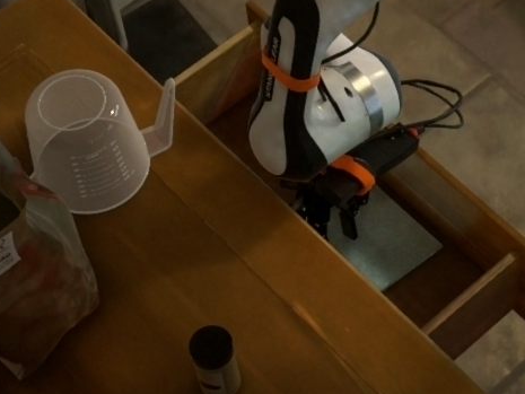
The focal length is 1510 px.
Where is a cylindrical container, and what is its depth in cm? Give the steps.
Pixel: (226, 375)
Edges: (199, 384), (239, 373)
Apparent span = sqrt((239 - 199)^2 + (384 - 373)^2) = 41 px
True span ≈ 4.1 cm
Depth = focal length * true span / apparent span = 1510 * 4.1 / 41 = 151.0 cm
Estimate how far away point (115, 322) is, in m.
1.61
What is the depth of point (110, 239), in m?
1.67
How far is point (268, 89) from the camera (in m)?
1.57
